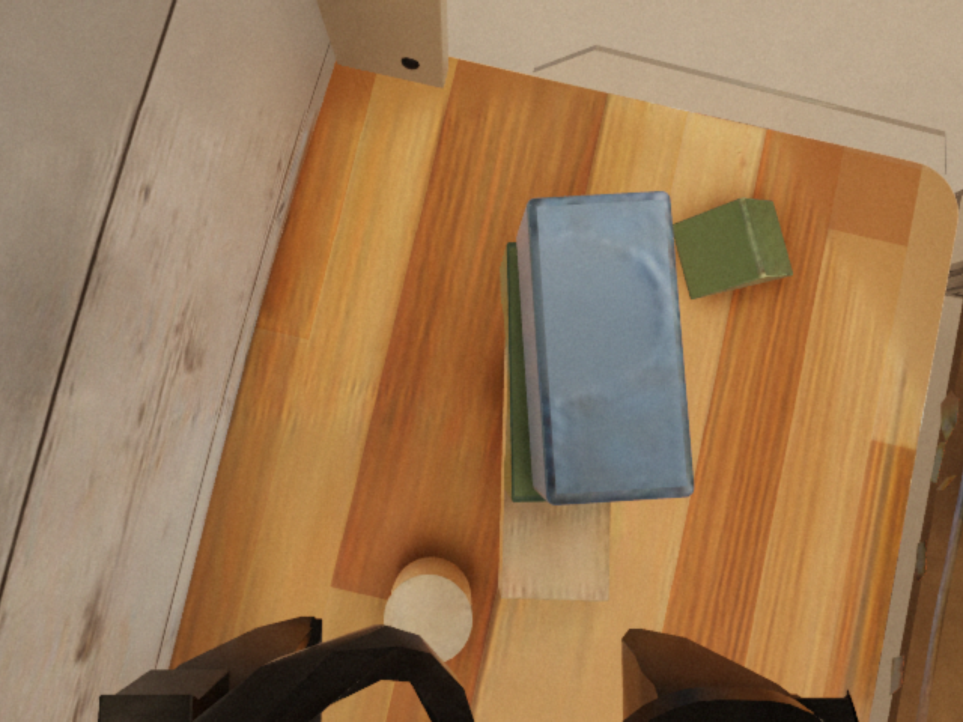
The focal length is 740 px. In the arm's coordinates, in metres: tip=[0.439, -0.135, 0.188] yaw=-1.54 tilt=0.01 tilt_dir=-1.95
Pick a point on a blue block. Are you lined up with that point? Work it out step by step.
Blue block: pixel (599, 346)
Spot straight below the gripper: (464, 543)
Offset right in the picture: about 0.024 m
Offset up in the picture: about 0.059 m
Picture right, in the arm's axes = (cos(yaw), sin(yaw)) = (cos(-1.54), sin(-1.54)) = (0.031, -1.000)
Picture up, in the arm's axes = (-sin(yaw), cos(yaw)) = (1.000, 0.031)
Move = offset right * picture right + offset up * picture up = 0.024 * (0.031, -1.000) + 0.059 * (1.000, 0.031) = (0.060, -0.022) m
New position = tip + move = (0.439, -0.135) + (0.060, -0.022) = (0.499, -0.157) m
Length of the move = sqrt(0.060^2 + (-0.022)^2) = 0.064 m
Lined up (within 0.02 m)? 0.064 >= 0.02, so no
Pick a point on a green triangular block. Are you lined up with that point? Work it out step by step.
Green triangular block: pixel (748, 232)
Spot straight below the gripper: (464, 543)
Offset right in the picture: about 0.098 m
Offset up in the picture: about 0.110 m
Picture right, in the arm's axes = (cos(yaw), sin(yaw)) = (cos(-1.54), sin(-1.54)) = (0.031, -1.000)
Picture up, in the arm's axes = (-sin(yaw), cos(yaw)) = (1.000, 0.031)
Move = offset right * picture right + offset up * picture up = 0.098 * (0.031, -1.000) + 0.110 * (1.000, 0.031) = (0.113, -0.095) m
New position = tip + move = (0.439, -0.135) + (0.113, -0.095) = (0.552, -0.230) m
Length of the move = sqrt(0.113^2 + (-0.095)^2) = 0.148 m
Lined up (within 0.02 m)? 0.148 >= 0.02, so no
